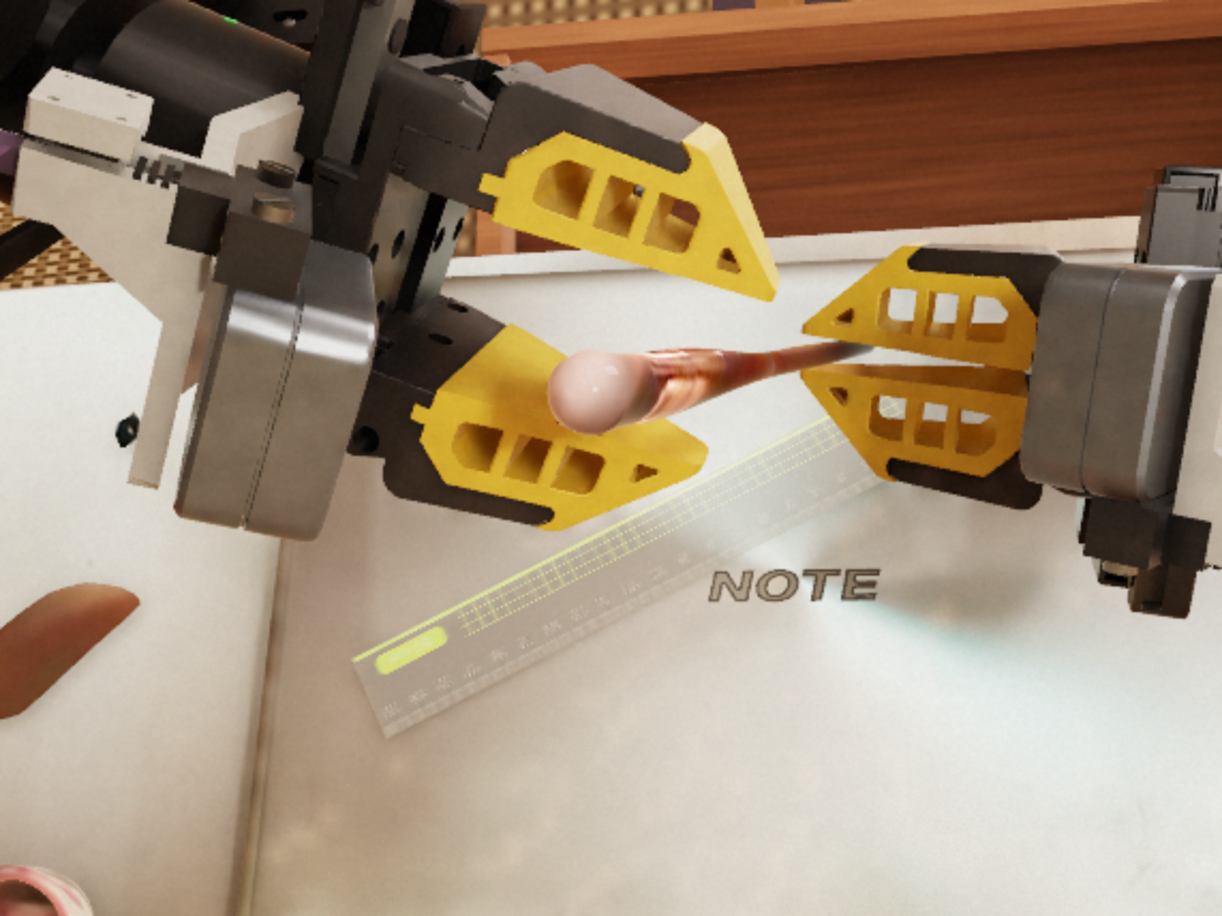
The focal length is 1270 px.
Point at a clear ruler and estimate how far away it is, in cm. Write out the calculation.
Position in the image: (735, 497)
Edge pixels: (595, 532), (634, 609)
Span in pixels = √((634 − 595)² + (609 − 532)²) = 86 px
Real span ≈ 3.0 cm
Distance from the camera = focal length × real span ÷ span in pixels = 1270 × 3.0 ÷ 86 = 44.3 cm
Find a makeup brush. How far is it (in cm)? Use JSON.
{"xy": [596, 405], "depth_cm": 23.0}
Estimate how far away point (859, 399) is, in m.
0.321
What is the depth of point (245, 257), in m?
0.187
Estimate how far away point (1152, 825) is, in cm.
38.3
